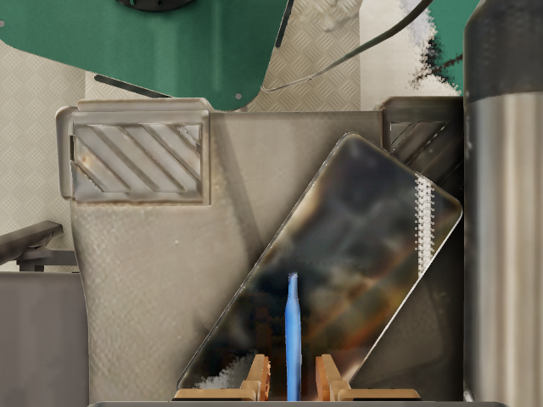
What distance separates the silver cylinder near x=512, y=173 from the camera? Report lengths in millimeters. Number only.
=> 164
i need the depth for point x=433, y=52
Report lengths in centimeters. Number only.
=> 33.9
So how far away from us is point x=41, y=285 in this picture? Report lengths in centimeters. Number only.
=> 50.5
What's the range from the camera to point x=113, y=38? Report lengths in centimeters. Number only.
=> 68.7
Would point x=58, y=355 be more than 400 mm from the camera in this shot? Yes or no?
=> yes
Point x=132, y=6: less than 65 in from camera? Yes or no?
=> yes
